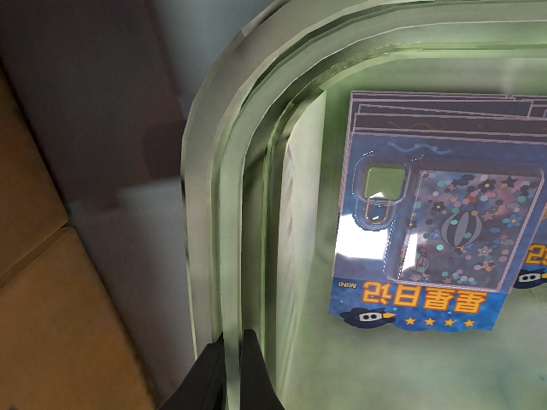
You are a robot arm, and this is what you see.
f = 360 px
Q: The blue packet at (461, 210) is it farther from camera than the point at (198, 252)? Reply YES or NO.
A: YES
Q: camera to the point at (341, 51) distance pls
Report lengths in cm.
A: Approximately 8.7 cm.
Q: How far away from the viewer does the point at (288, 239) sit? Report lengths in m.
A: Looks like 0.142 m.
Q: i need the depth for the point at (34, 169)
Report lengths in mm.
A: Roughly 280 mm.
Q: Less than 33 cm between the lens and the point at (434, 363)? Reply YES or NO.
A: YES
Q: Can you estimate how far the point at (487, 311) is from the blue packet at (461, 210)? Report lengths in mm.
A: Somewhere around 78 mm.
